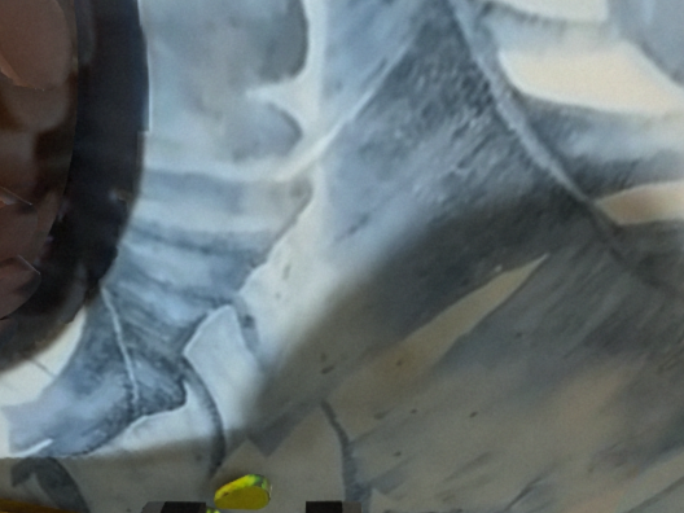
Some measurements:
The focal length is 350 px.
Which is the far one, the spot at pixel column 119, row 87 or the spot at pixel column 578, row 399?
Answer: spot at pixel column 578, row 399
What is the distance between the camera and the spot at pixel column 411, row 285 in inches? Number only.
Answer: 3.7
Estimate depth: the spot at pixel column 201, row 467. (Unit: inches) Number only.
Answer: 4.0
